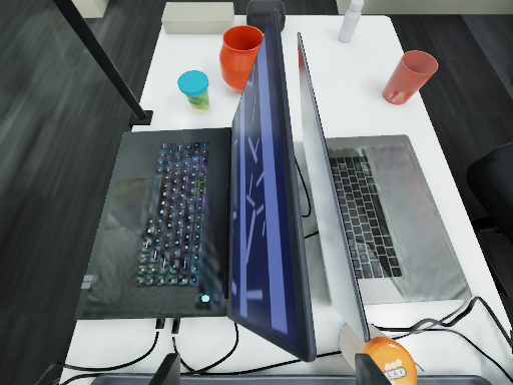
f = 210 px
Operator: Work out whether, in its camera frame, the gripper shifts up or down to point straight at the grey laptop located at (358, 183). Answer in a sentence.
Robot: Go up to aim at the grey laptop located at (358, 183).
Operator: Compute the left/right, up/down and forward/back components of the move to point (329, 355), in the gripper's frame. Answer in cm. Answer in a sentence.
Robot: The TCP reaches point (329, 355) after a tool-frame translation of 11.5 cm to the right, 16.7 cm down and 24.7 cm forward.
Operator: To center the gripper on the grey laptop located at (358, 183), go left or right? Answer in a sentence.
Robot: It's right for the grey laptop located at (358, 183).
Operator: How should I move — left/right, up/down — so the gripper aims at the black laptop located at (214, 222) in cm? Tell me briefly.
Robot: 8.7 cm to the left and 4.8 cm up, roughly.
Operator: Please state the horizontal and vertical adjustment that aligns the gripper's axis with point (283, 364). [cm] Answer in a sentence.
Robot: To center point (283, 364) on the tool axis, the gripper moves 3.8 cm to the right and 17.9 cm down.
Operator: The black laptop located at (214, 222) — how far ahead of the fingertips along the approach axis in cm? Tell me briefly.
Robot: 30.1 cm from the fingertips.
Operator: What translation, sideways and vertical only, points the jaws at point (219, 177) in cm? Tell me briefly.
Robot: Approximately 8.3 cm to the left and 13.9 cm up.
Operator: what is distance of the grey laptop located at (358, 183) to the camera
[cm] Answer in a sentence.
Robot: I'd estimate 46.9 cm.
